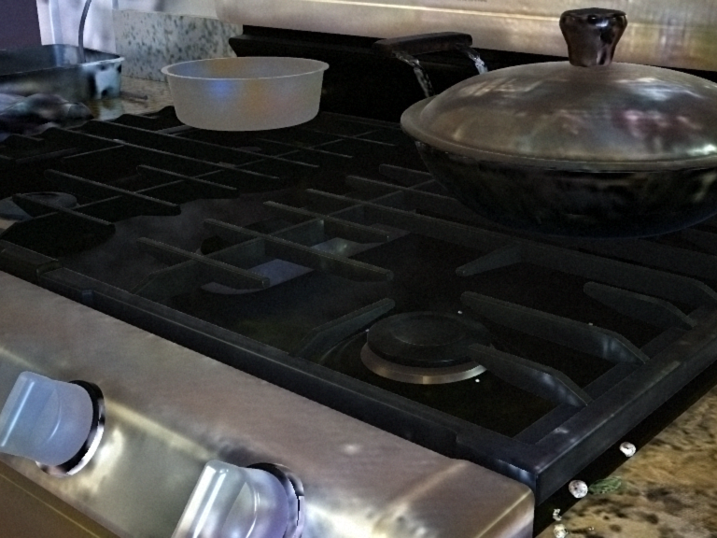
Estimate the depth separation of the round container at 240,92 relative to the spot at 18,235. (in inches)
Just about 9.5 inches.
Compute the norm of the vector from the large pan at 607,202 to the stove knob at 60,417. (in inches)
roughly 13.3 inches
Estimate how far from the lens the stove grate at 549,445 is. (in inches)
16.9 inches, roughly.
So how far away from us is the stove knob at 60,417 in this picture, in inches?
Depth: 19.2 inches.
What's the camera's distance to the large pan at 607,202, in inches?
Close to 23.7 inches.
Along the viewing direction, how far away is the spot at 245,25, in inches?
About 47.5 inches from the camera.
